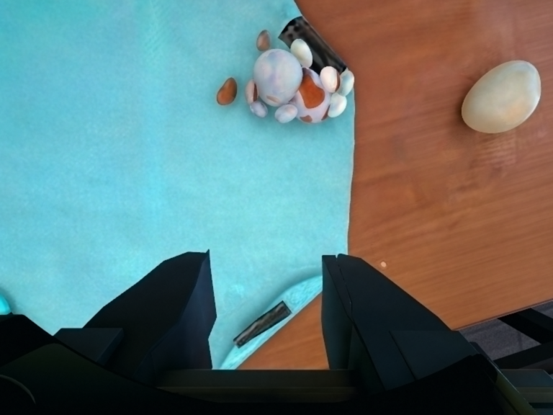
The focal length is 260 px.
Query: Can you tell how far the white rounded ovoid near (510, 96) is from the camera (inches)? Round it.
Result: It's roughly 7 in from the lens.
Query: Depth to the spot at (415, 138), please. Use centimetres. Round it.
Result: It's roughly 20 cm from the lens.
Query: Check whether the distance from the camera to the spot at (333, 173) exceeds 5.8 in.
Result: Yes.
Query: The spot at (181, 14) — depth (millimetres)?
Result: It's roughly 175 mm from the lens.
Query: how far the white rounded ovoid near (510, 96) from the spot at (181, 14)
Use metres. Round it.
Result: ~0.22 m
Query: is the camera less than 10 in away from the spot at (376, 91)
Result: Yes.
